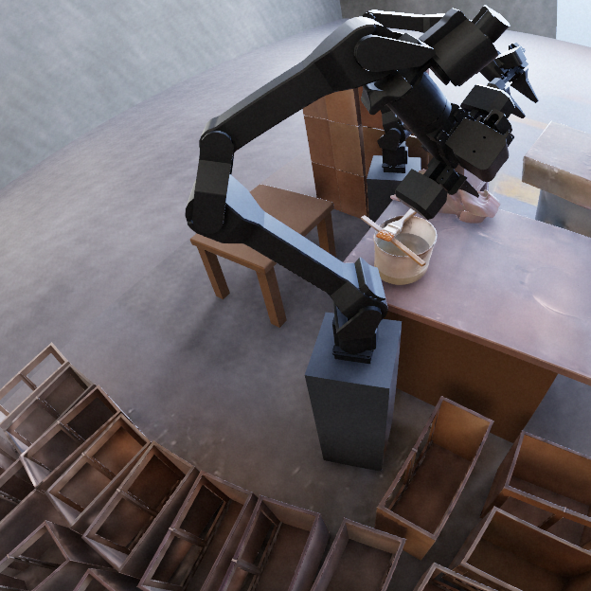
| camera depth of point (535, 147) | 931 millimeters |
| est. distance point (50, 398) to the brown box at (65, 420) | 162 millimeters |
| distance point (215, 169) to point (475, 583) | 727 millimeters |
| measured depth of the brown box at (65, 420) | 878 millimeters |
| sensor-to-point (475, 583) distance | 524 millimeters |
